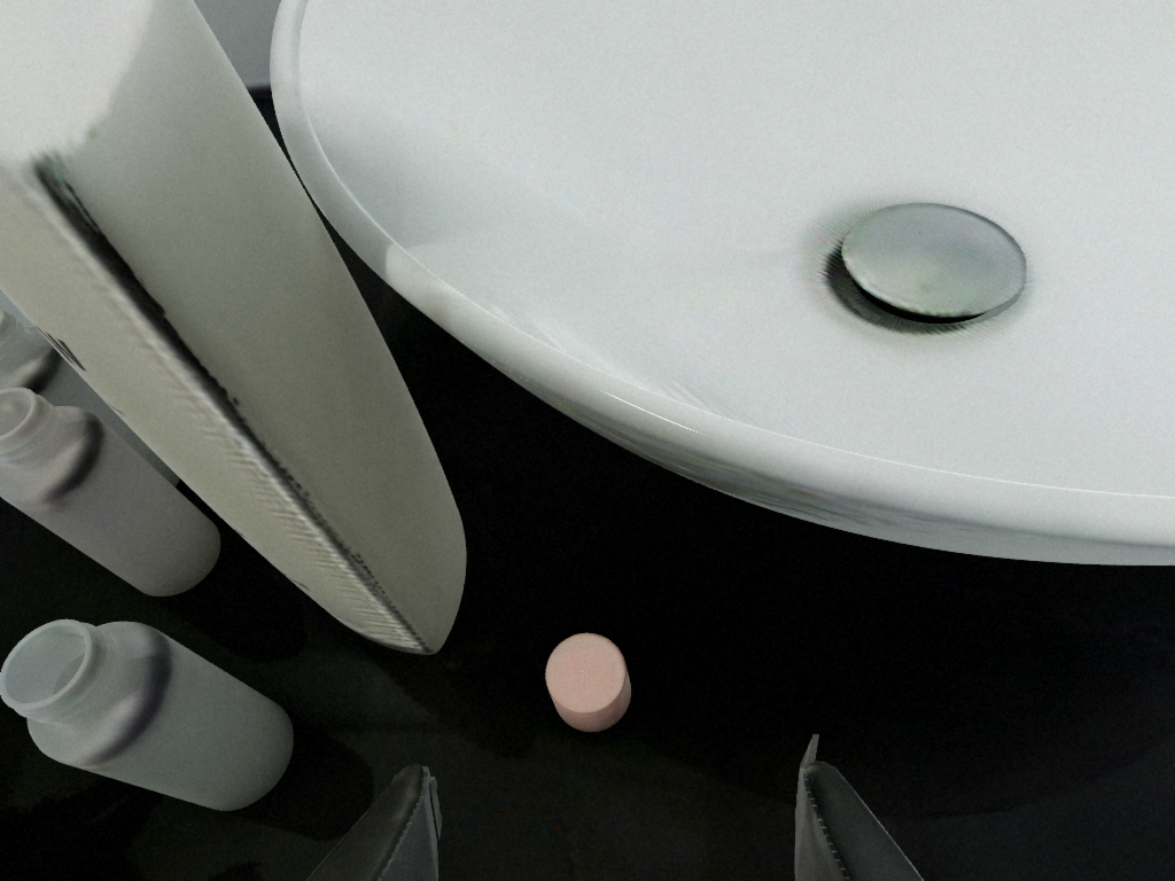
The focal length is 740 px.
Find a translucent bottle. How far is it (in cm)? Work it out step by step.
Location: (107, 724)
Edges: (125, 782), (169, 636)
Apparent size = sqrt((169 - 125)^2 + (782 - 636)^2) = 152 px
Real size: about 3.5 cm
Distance = focal length * real size / apparent size = 740 * 3.5 / 152 = 17.0 cm
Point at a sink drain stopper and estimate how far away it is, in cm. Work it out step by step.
Location: (925, 251)
Edges: (842, 260), (1025, 260)
Apparent size = 1025 - 842 = 183 px
Real size: about 6.7 cm
Distance = focal length * real size / apparent size = 740 * 6.7 / 183 = 27.1 cm
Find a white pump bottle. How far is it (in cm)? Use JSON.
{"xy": [173, 326], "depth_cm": 11.7}
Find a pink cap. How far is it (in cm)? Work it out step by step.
Location: (583, 688)
Edges: (576, 634), (600, 730)
Apparent size = sqrt((600 - 576)^2 + (730 - 634)^2) = 99 px
Real size: about 2.9 cm
Distance = focal length * real size / apparent size = 740 * 2.9 / 99 = 21.7 cm
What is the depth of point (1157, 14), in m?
0.285
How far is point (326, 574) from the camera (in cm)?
19.1
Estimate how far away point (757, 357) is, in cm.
25.0
